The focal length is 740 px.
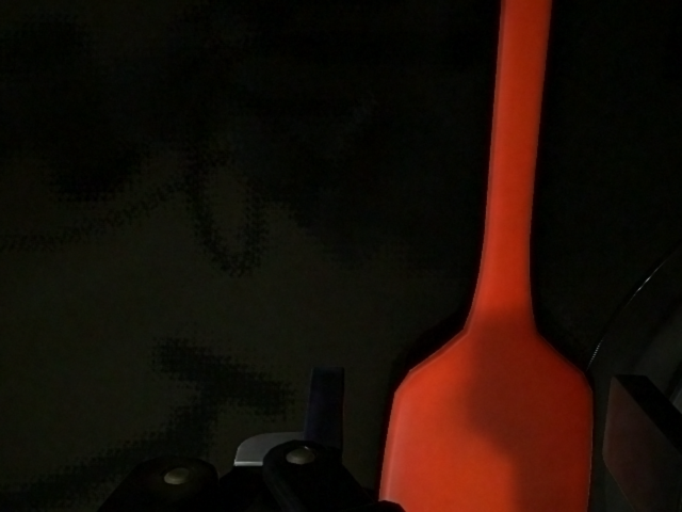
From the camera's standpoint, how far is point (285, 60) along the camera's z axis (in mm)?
237

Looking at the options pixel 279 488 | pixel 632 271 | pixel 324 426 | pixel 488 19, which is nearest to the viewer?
pixel 279 488

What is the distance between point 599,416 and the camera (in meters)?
0.26

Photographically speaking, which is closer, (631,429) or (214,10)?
(631,429)

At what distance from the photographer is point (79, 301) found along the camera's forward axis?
26.1 centimetres

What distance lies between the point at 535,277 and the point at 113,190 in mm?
146

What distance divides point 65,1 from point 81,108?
3.3cm

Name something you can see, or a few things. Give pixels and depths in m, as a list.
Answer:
- red spatula (498, 424): 0.254 m

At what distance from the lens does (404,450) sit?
0.26 m

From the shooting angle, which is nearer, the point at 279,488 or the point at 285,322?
the point at 279,488

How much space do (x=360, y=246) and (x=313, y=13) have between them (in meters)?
0.08

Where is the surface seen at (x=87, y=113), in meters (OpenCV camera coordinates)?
(-0.083, -0.047, 0.243)

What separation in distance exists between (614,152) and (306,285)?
0.11 m

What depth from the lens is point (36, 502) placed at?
11.13 inches

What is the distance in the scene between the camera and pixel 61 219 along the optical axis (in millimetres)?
253

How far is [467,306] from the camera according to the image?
0.26 m

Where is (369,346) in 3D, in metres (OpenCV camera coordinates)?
(0.010, 0.032, 0.262)

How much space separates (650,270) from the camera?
251 mm
